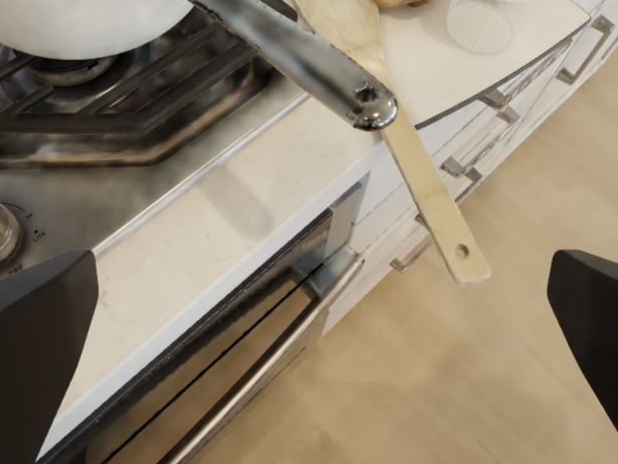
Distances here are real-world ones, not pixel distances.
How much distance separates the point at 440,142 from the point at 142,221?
415 millimetres

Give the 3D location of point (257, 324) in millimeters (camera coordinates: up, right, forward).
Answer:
(-93, -54, 599)

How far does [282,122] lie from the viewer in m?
0.44

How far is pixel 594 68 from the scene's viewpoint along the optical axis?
57.10 inches

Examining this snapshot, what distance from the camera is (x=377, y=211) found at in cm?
70.5

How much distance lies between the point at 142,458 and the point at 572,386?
1013mm

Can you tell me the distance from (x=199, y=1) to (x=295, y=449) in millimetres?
1110

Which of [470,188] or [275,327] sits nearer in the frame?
[275,327]

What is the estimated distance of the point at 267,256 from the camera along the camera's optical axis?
0.43 metres

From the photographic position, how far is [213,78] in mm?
395

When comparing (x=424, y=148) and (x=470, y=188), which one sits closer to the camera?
(x=424, y=148)

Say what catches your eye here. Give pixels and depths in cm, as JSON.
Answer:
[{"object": "hob grate", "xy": [175, 99], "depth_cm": 38.6}, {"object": "clear plastic cup", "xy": [489, 15], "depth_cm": 41.8}]

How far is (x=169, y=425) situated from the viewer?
636 millimetres

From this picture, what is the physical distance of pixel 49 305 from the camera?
87 millimetres

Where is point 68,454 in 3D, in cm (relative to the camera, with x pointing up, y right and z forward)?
(-16.6, -18.2, 43.9)

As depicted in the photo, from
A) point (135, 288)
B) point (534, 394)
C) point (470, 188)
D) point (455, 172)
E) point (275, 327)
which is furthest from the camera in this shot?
point (534, 394)

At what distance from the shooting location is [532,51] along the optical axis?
46.6 cm

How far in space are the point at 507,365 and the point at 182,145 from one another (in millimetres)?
1115
